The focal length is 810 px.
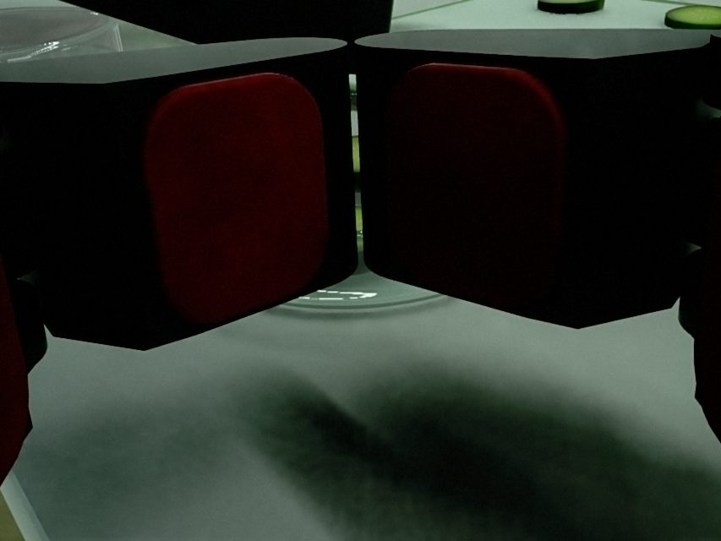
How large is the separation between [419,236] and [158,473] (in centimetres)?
5.8

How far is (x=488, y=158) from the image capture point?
113 millimetres

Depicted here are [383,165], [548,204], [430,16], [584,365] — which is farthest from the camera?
[430,16]

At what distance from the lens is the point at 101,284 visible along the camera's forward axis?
0.113 meters

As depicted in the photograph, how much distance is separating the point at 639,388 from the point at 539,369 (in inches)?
0.71

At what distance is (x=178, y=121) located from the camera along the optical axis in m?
0.106

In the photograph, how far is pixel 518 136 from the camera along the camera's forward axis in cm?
10.8

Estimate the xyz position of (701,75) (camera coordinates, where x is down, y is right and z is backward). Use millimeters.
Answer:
(-26, 46, -110)

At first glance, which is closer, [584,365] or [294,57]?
[294,57]

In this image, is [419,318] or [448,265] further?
[419,318]

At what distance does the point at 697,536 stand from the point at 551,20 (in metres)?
0.312

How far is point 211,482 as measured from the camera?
131 millimetres

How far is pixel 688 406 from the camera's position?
14.3 centimetres

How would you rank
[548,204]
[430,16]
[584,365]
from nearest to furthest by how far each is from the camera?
[548,204] → [584,365] → [430,16]

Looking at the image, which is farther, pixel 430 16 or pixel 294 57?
pixel 430 16

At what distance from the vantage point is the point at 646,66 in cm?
10.5

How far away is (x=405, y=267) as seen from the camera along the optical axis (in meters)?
0.129

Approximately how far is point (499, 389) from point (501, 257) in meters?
0.041

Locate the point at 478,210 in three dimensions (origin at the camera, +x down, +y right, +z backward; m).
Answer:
(-0.009, 0.017, -0.116)

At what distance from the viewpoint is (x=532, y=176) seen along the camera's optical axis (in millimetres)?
109

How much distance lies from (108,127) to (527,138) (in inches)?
2.15

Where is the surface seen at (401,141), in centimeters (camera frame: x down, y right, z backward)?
(-1.9, 0.6, -12.2)

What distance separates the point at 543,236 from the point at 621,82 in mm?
22
